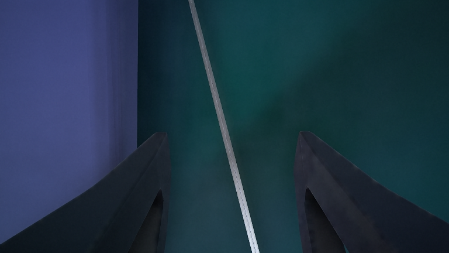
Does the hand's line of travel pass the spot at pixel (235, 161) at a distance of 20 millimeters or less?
Yep
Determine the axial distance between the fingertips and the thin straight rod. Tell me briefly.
Around 13 millimeters to go.
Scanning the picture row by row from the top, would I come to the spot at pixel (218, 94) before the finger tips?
Yep.
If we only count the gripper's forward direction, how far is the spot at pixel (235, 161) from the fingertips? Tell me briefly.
6 millimeters ahead.
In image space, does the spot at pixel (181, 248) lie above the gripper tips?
Nope.
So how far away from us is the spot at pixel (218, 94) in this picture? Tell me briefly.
Around 103 millimeters.
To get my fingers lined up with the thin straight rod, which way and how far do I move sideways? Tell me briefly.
8 millimeters left or so.
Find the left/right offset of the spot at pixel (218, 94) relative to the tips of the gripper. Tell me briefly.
Approximately 4 millimeters left.
